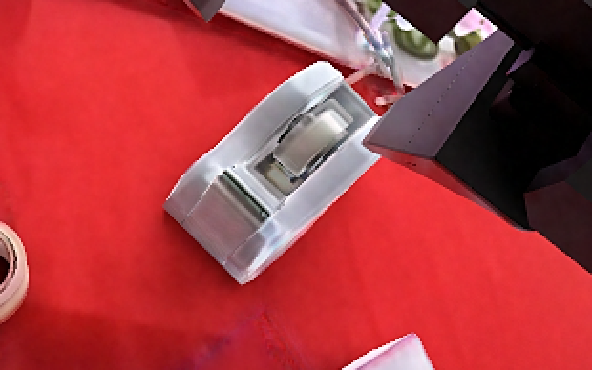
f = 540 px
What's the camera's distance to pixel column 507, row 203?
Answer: around 4.5 in
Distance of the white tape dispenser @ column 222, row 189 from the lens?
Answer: around 8.1 in
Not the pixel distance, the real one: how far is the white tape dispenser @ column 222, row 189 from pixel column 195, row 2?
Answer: around 2.8 in
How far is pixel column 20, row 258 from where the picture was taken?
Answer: around 6.7 in
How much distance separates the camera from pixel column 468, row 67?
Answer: around 5.4 in
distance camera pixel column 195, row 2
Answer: around 6.4 in
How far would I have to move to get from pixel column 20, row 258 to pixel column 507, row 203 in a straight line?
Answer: around 5.9 in
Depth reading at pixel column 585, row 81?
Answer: around 4.2 in
